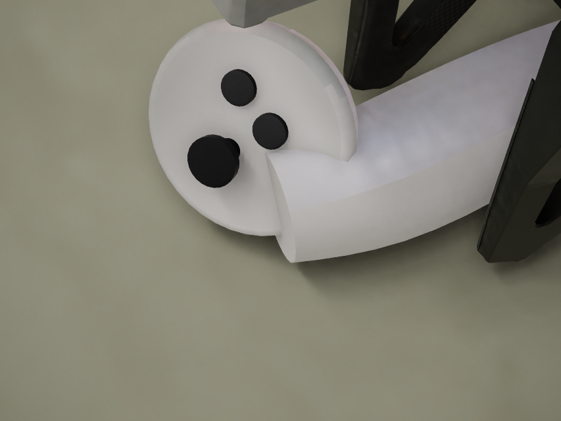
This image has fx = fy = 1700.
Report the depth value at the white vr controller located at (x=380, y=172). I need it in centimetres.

39.8

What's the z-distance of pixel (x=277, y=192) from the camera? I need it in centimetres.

40.3

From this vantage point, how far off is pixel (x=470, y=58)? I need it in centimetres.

41.7

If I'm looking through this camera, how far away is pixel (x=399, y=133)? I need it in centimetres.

40.1

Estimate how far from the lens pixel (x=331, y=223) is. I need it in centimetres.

39.8

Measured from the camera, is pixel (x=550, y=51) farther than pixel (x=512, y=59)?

Nope.

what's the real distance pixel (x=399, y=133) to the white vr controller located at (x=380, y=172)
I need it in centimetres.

1.1

